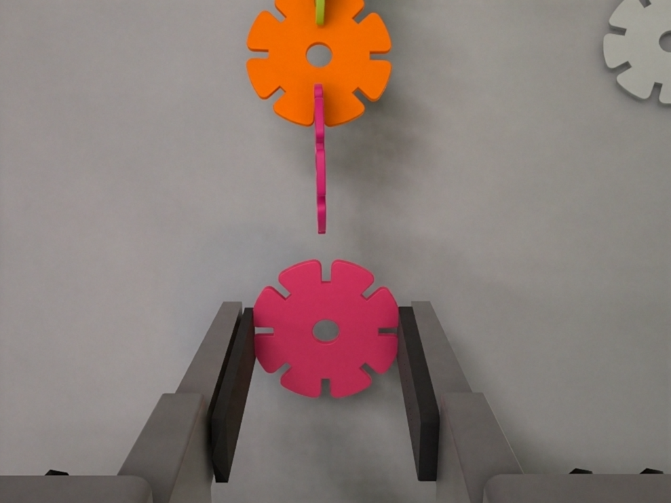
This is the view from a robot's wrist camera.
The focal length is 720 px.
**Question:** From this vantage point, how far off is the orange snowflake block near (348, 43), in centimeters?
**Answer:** approximately 16.1 cm

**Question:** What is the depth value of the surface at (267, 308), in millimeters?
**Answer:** approximately 153 mm

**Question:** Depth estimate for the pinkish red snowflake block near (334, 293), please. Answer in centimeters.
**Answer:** approximately 15.2 cm

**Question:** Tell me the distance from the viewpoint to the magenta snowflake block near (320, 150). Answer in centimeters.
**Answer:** approximately 14.3 cm

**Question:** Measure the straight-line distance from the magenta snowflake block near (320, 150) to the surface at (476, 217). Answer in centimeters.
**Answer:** approximately 6.4 cm

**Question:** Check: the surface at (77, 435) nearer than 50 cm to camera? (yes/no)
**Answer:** yes

